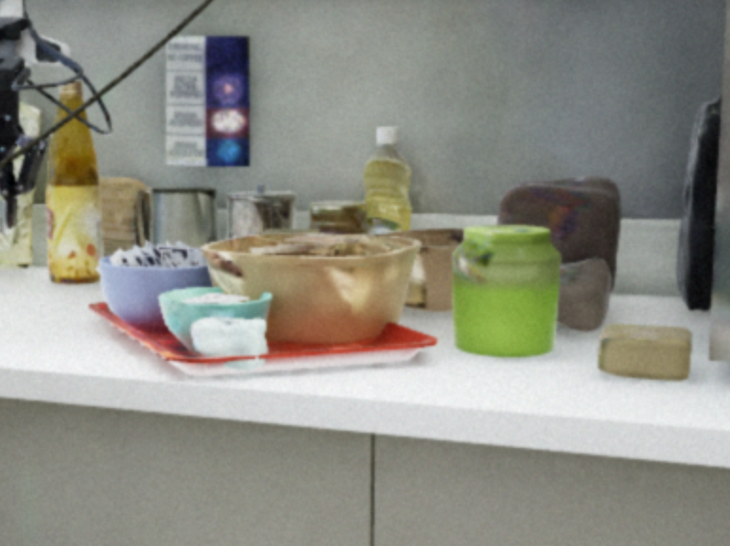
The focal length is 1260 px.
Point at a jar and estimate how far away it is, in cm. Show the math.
Pixel: (513, 259)
Endpoints: (506, 225), (506, 357)
Size in the image = 357 - 225 = 132 px
Actual size: about 13.0 cm
Depth = focal length * actual size / size in the image = 1260 * 13.0 / 132 = 124.1 cm
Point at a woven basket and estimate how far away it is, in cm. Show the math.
Pixel: (364, 284)
Endpoints: (221, 290), (406, 290)
Size in the image = 406 - 221 = 185 px
Actual size: about 19.0 cm
Depth = focal length * actual size / size in the image = 1260 * 19.0 / 185 = 129.4 cm
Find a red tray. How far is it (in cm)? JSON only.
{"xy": [362, 354], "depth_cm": 117.0}
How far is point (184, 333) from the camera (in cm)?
119.8
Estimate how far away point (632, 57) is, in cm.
155.1
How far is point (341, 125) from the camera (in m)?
1.715
